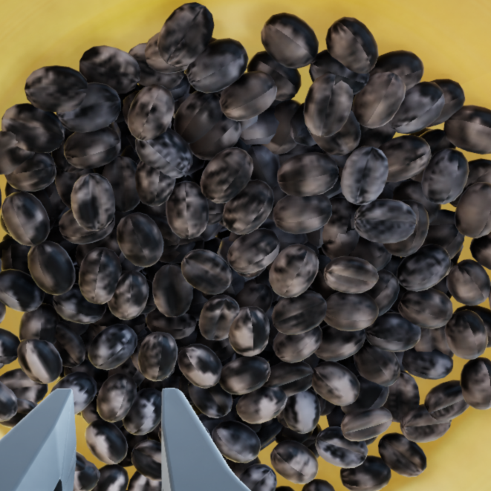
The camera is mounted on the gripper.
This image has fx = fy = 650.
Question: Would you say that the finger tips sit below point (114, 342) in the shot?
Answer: Yes.

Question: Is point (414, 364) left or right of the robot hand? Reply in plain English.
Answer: To grasp point (414, 364), the jaws have to slide right.

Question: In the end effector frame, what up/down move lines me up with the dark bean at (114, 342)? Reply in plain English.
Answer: From the hand camera's perspective, the dark bean at (114, 342) is offset from the gripper centerline by 0.002 metres up.

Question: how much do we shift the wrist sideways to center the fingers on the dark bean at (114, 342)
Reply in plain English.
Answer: In the left-right direction, the dark bean at (114, 342) is displaced from the claw by 0.002 metres to the left.

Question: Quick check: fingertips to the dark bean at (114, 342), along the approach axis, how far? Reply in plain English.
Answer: The dark bean at (114, 342) lies ahead of the gripper tips, along the gripper axis, by 0.020 metres.

